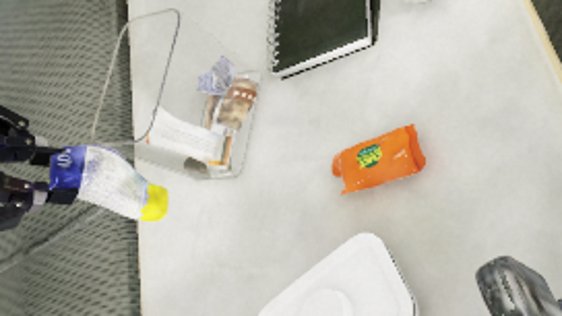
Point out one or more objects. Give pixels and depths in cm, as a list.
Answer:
- white container lid (352, 302): 69.5 cm
- orange packet (383, 155): 73.4 cm
- clear container (201, 143): 82.9 cm
- blue packet (129, 188): 69.3 cm

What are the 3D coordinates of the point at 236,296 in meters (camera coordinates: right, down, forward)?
(-0.047, 0.149, 0.829)

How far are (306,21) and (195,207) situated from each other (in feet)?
0.857

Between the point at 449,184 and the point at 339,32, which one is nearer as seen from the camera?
the point at 449,184

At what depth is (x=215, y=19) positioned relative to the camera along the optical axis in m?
1.023

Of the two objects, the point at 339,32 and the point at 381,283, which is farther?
the point at 339,32

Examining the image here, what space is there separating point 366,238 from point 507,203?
0.134m

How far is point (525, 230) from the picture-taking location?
0.640m

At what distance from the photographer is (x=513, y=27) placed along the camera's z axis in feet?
2.343

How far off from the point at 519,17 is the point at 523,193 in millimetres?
181

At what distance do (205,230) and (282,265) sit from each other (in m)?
0.132

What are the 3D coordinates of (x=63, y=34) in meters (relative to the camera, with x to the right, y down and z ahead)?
(-0.402, -0.231, 1.409)

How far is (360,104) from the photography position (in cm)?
80.7

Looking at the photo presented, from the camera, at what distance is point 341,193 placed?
2.494ft

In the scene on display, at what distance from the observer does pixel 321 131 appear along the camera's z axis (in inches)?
32.71

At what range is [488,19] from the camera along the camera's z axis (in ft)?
2.416

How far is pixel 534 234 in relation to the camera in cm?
63.4
